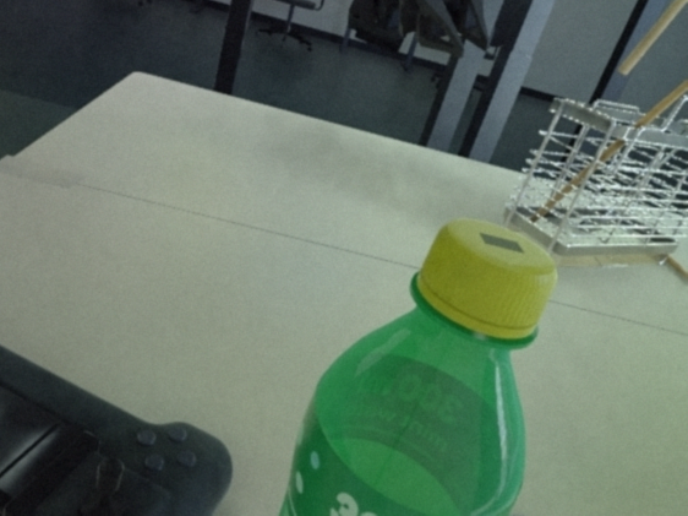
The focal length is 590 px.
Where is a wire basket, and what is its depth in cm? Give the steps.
Position in the image: (640, 246)
Edge pixels: (594, 101), (594, 265)
Apparent size = 265 − 101 = 164 px
True size ≈ 16.2 cm
Distance = focal length × true size / apparent size = 590 × 16.2 / 164 = 58.3 cm
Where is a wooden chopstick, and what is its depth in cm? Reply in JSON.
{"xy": [672, 12], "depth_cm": 48.7}
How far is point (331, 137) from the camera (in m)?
0.778
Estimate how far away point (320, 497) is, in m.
0.152
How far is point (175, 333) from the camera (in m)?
0.336
